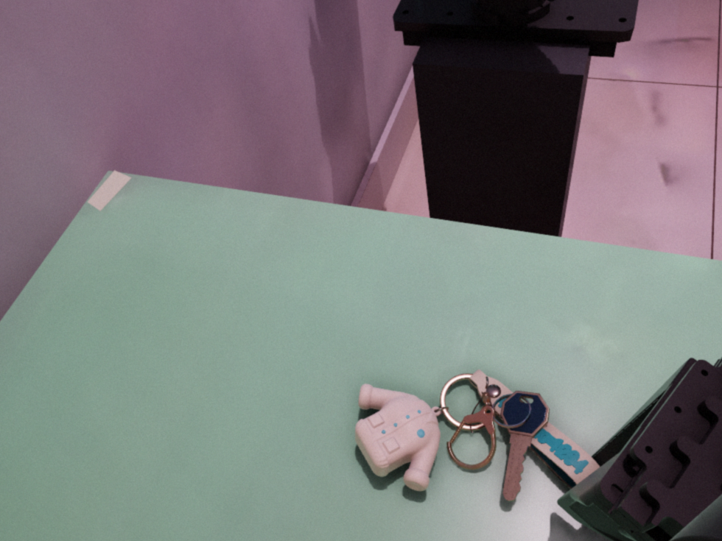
The spot at 135,311 and the key ring near 379,433: which of them is farther from the lens?

My answer is the spot at 135,311.

How far does the camera sit from the spot at 52,294? (Unit: cm)

I'd say 42.9 centimetres.

Is the spot at 394,240 more distant from the camera than 56 centimetres? True or false?

False.

For my depth test, please say which of the spot at 211,370 and the spot at 516,495 is the farther object.

My answer is the spot at 211,370.

How far back from the lens is the spot at 25,345? (Unit: cm)

The camera is 40.8 centimetres from the spot at 25,345.

Given 82 centimetres, is the spot at 552,285 nearer the camera than that? True or false?

True.

I need the actual distance from the spot at 394,240 to the key ring near 379,433, not the on-screen one. (Unit: cm)

Around 14.5 centimetres.

